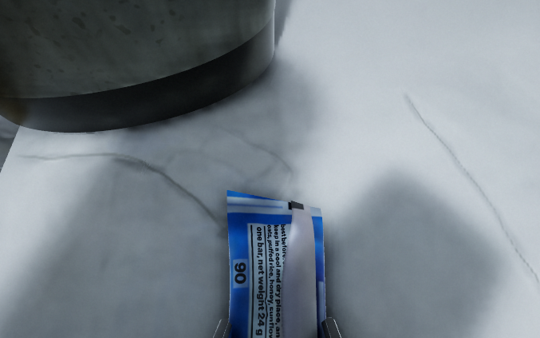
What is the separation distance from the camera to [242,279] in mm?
132

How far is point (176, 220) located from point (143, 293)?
3.9cm

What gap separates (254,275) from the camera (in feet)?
0.435

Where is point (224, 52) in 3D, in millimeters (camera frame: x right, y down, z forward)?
(-24, -63, 173)

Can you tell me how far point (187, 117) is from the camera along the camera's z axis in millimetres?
203

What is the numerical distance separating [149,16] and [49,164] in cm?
11.5

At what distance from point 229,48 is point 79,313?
15.3cm

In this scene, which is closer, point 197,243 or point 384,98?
point 197,243

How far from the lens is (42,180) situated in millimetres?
187

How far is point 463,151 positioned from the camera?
0.595ft

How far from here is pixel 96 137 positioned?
19.9 centimetres

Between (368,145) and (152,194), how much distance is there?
0.422ft

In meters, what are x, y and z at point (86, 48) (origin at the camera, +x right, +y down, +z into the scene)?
(-0.080, -0.053, 0.141)

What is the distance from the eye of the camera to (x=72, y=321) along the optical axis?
15.0 centimetres

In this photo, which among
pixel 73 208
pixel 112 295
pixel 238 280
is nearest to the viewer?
pixel 238 280

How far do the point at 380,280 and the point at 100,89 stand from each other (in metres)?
0.170

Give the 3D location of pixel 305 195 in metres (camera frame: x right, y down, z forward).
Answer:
(0.020, 0.015, 0.174)

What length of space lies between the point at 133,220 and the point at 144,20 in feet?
0.327

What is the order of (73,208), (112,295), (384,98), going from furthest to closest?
(384,98), (73,208), (112,295)

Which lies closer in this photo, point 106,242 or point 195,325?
point 195,325

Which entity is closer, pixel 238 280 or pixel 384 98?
pixel 238 280

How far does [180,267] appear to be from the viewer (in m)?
0.159

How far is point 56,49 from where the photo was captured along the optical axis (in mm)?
139
